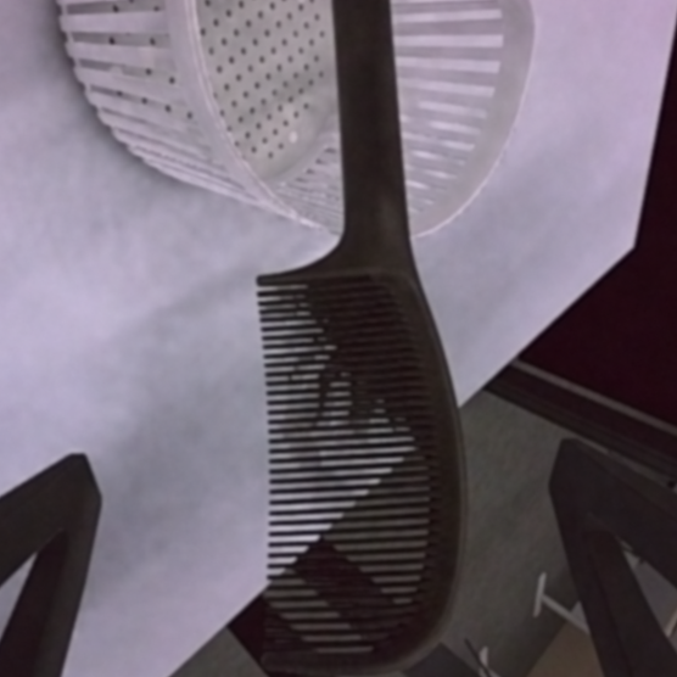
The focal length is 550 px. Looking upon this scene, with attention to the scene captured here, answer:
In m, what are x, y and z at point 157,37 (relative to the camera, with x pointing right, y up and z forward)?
(-0.064, 0.106, 0.202)

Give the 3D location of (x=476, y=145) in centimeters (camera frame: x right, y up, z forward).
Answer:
(5.3, 7.4, 22.1)

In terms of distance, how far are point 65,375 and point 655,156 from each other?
4.545 feet

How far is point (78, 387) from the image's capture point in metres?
0.23

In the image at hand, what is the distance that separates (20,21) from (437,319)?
0.967 feet

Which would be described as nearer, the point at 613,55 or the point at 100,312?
the point at 100,312

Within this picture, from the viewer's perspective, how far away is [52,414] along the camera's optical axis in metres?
0.22

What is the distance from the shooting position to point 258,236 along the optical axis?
26.6cm

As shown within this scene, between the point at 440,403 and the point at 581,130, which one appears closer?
the point at 440,403

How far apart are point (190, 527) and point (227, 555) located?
0.04 m

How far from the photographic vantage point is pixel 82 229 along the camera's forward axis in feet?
0.68

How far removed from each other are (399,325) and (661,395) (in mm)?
1676

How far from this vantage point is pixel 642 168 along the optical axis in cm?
55.6

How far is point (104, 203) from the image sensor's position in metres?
0.21

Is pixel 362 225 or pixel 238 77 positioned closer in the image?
pixel 362 225

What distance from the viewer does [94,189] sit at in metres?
0.21

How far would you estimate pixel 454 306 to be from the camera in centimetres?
41.1
